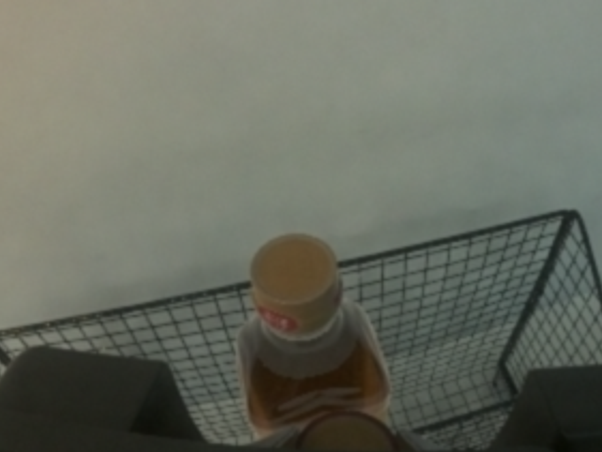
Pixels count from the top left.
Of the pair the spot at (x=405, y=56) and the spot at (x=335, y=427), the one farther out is the spot at (x=405, y=56).
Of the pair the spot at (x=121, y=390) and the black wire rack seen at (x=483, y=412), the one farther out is the black wire rack seen at (x=483, y=412).
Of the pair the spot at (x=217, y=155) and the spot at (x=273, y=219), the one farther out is the spot at (x=273, y=219).
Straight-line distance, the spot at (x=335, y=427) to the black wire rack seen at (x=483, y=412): 137 millimetres.
